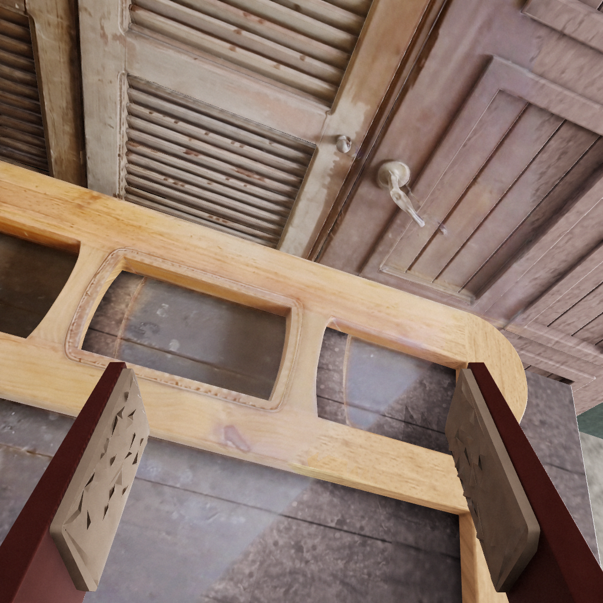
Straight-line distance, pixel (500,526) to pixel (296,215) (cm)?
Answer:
92.0 cm
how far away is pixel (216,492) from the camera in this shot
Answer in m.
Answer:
0.620 m
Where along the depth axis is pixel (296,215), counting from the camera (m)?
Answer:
0.976 m
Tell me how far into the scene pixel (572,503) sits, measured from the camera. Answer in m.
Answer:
0.776 m
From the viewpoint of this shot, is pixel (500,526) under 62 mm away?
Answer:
No
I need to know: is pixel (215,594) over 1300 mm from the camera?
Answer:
No
